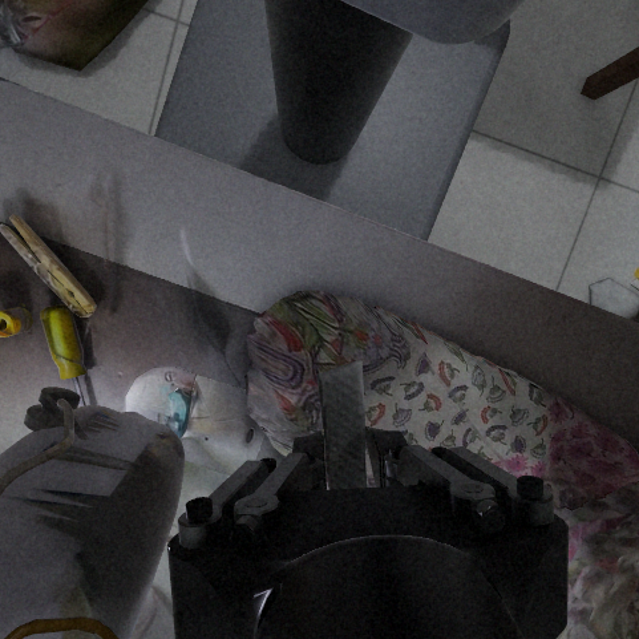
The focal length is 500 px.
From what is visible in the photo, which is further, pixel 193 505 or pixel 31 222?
pixel 31 222

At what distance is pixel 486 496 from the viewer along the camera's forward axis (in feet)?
0.38

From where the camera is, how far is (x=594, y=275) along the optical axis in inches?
44.62

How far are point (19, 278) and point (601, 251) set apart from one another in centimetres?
115.3

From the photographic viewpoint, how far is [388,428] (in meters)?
0.32

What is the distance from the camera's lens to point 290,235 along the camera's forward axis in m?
0.34

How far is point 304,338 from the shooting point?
32.5cm

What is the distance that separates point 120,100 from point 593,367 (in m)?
1.02

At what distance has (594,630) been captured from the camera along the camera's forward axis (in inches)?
14.05

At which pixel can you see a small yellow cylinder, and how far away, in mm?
[9, 324], 321 mm

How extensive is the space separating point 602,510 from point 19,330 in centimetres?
42.2

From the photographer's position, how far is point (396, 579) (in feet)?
0.25

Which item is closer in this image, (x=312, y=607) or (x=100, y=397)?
(x=312, y=607)

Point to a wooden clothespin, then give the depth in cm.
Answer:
(51, 276), 33.0 cm

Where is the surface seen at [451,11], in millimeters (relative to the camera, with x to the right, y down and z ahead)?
(61, -143, 239)

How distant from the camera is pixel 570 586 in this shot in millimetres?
358

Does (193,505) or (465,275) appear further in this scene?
(465,275)

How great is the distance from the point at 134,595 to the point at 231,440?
20.0 centimetres

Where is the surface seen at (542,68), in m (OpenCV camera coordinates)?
(0.470, -0.526, 1.071)
